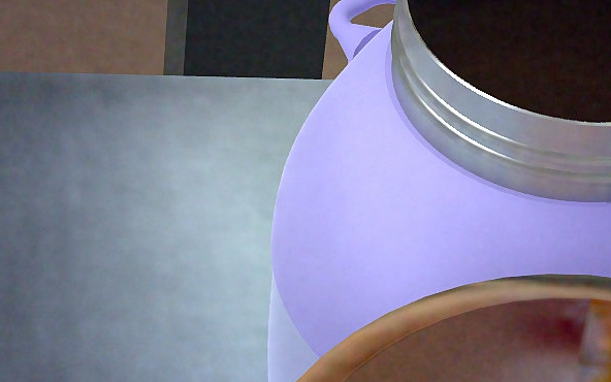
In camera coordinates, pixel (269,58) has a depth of 36.6 inches.
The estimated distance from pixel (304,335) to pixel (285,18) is 13.6 inches.
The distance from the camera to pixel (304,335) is 23.0 inches.
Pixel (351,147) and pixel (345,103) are 0.5 inches apart.
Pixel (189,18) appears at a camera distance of 36.0 inches.
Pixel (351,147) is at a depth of 22.4 inches.
